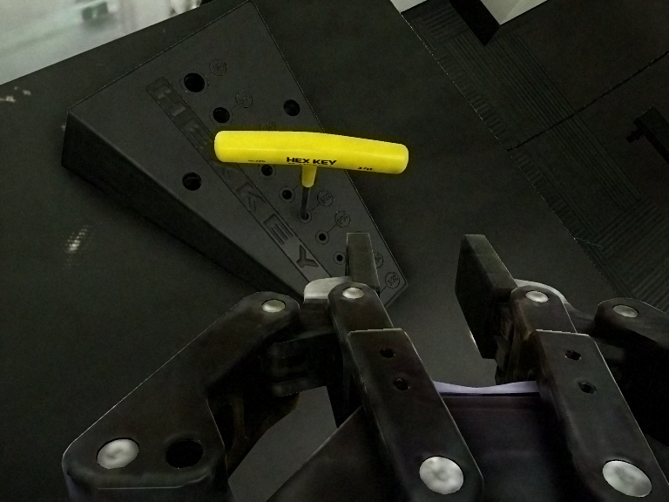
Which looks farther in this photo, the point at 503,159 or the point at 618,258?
the point at 618,258

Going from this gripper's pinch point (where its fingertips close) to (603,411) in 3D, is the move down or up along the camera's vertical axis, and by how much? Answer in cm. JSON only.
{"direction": "down", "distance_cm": 2.2}

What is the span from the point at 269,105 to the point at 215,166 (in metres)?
0.051

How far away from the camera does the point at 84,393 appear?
0.918ft

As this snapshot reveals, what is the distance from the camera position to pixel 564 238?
1.265 feet

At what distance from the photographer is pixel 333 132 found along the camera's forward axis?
0.364 m

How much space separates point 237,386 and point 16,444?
224 mm

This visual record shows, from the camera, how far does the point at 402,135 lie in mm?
377

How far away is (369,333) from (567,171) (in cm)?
140.4

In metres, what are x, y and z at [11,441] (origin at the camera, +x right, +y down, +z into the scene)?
(-0.160, 0.094, 0.265)

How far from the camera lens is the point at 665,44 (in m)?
1.598

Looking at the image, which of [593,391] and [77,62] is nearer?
[593,391]

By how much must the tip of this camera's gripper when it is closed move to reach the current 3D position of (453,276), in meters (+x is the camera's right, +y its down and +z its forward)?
(0.054, 0.014, 0.182)

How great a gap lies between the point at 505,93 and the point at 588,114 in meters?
0.247

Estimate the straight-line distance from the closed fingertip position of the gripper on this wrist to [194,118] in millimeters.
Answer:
178

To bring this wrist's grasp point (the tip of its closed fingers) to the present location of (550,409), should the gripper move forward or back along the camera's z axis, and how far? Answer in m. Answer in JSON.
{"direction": "back", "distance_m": 0.083}

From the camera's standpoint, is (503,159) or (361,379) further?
(503,159)

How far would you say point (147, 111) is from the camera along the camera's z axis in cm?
28.8

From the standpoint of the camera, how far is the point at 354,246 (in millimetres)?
156

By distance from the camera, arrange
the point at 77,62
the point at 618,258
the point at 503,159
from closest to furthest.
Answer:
1. the point at 77,62
2. the point at 503,159
3. the point at 618,258

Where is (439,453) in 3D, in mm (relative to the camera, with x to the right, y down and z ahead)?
(15, 29, 76)

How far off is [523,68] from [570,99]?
6.01 inches

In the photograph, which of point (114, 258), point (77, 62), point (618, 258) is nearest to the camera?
point (114, 258)

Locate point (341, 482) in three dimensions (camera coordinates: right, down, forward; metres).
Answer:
(0.001, 0.034, 0.080)

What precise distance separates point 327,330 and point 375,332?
0.069ft

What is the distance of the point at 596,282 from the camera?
1.251 ft

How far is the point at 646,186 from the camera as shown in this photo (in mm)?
1413
